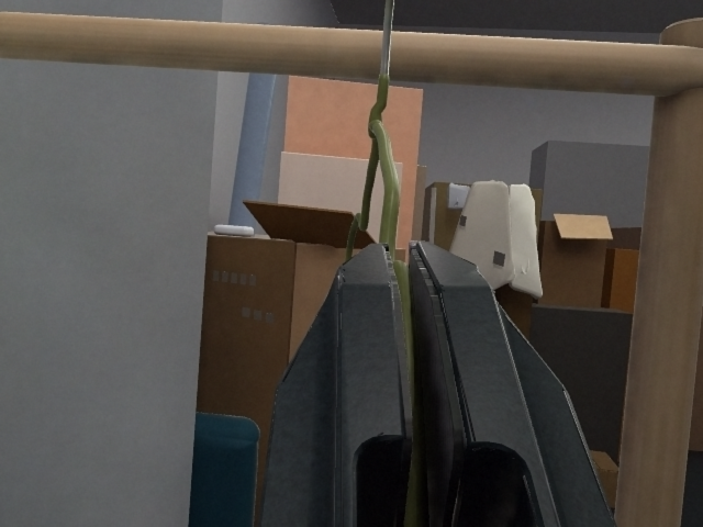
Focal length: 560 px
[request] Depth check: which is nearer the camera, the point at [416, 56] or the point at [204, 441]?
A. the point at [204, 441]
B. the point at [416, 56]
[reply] B. the point at [416, 56]
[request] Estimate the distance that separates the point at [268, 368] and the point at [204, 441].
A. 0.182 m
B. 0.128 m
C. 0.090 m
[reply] A. 0.182 m
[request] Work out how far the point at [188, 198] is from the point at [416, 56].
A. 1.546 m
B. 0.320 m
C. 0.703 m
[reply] C. 0.703 m
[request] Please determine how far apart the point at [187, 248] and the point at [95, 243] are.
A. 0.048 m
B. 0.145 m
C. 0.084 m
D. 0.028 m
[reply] B. 0.145 m
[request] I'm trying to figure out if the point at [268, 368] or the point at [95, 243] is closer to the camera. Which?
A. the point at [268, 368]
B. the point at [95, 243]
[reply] B. the point at [95, 243]
